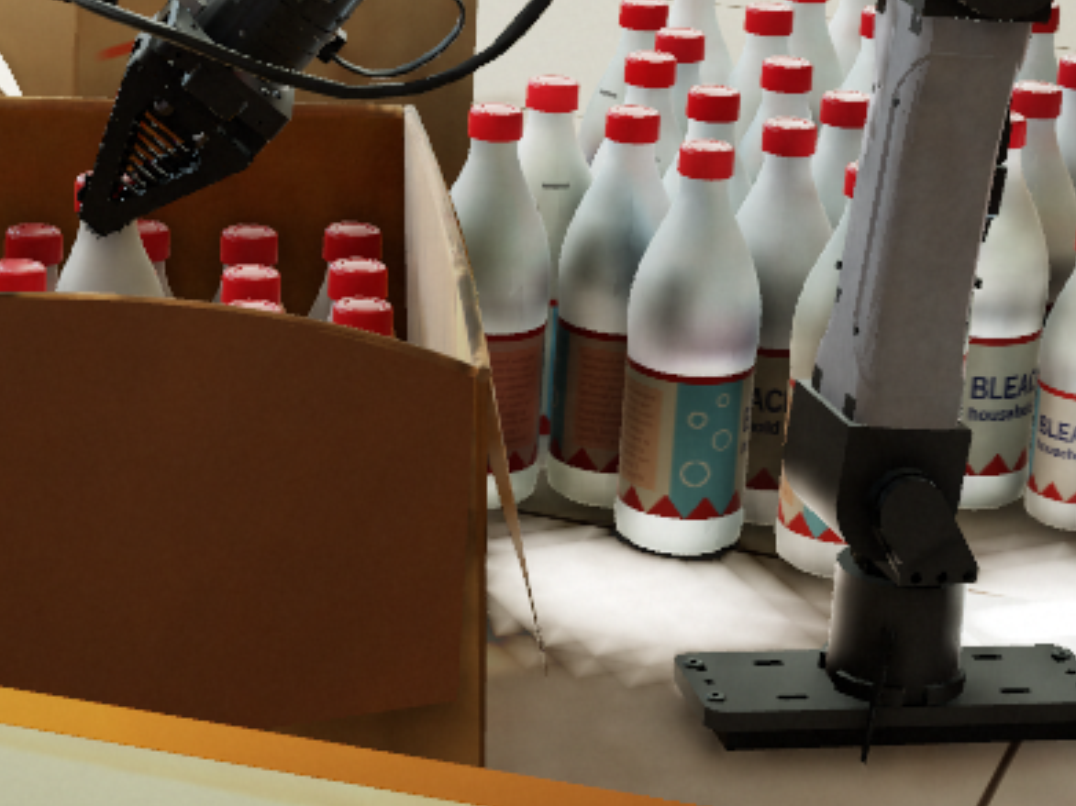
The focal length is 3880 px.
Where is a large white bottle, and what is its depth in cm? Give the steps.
Pixel: (675, 416)
Opposite edges: (672, 552), (706, 181)
Span in pixels = sqrt((706 - 672)**2 + (552 - 181)**2) = 373 px
Actual span ~ 19.8 cm
Distance = focal length * actual span / span in pixels = 3880 * 19.8 / 373 = 206.0 cm
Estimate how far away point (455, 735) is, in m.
1.62
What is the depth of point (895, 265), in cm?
176.2
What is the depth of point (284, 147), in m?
1.99
